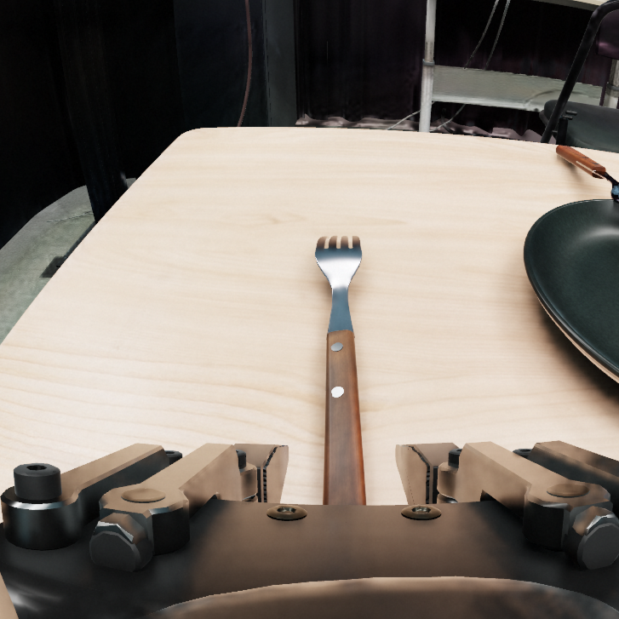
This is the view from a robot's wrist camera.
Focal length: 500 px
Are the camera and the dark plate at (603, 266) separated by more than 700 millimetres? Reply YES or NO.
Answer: NO
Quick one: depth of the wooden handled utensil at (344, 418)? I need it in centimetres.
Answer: 19.9 centimetres
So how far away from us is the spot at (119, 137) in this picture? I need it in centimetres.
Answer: 133.3 centimetres
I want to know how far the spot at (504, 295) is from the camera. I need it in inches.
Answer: 10.9 inches
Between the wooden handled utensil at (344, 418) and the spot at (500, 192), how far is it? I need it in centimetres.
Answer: 27.1 centimetres
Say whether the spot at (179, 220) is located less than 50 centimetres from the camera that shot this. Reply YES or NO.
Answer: YES
